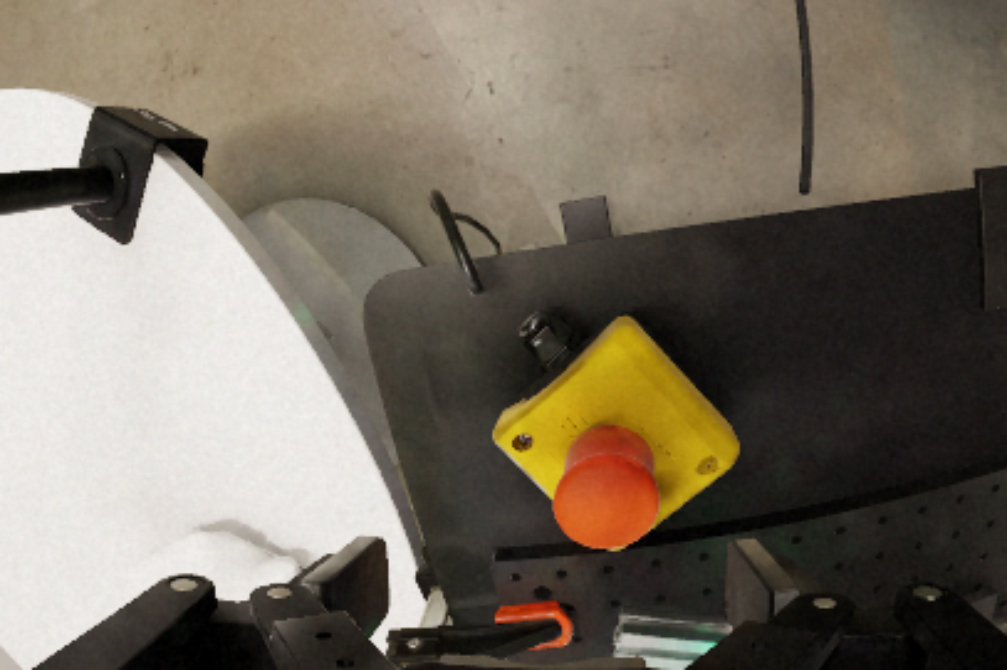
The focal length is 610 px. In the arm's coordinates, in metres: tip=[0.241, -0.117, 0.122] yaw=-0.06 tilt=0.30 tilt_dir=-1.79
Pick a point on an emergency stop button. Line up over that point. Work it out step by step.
Emergency stop button: pixel (624, 453)
Spot straight below the gripper: (576, 427)
Offset right in the picture ≈ 0.019 m
Offset up in the picture ≈ 0.003 m
Picture right, in the arm's axes = (cos(yaw), sin(yaw)) = (cos(-0.06), sin(-0.06)) = (0.998, -0.060)
Picture up, in the arm's axes = (-sin(yaw), cos(yaw)) = (0.060, 0.998)
Move = offset right · picture right + offset up · picture up = 0.019 · (0.998, -0.060) + 0.003 · (0.060, 0.998) = (0.019, 0.002) m
Goal = tip + move = (0.241, -0.117) + (0.019, 0.002) = (0.260, -0.115) m
Distance to move = √(0.019² + 0.002²) = 0.019 m
Lined up to begin with (within 0.02 m)? 0.019 < 0.02, so yes
